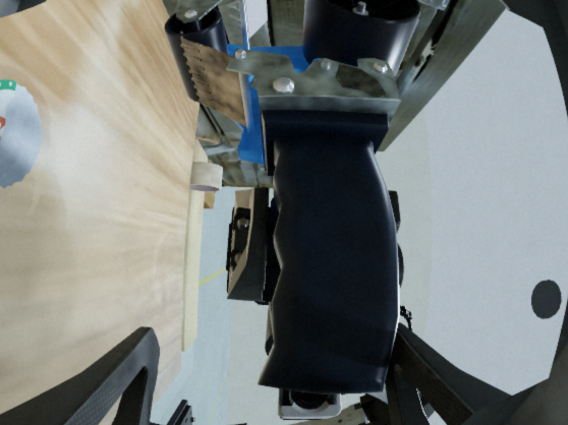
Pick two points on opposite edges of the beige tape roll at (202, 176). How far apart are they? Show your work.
Physical span ≈ 6.7 cm
Edges: (190, 175), (221, 178)
Apparent span = sqrt((221 - 190)^2 + (178 - 175)^2) = 31 px
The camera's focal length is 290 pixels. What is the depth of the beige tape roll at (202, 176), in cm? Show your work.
Depth = focal length * physical span / apparent span = 290 * 6.7 / 31 = 62.7 cm
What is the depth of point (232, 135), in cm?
141.2
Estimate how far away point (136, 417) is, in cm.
7.1
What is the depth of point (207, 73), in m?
0.135
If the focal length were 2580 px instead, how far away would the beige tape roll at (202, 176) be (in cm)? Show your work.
Depth = focal length * physical span / apparent span = 2580 * 6.7 / 31 = 557.6 cm
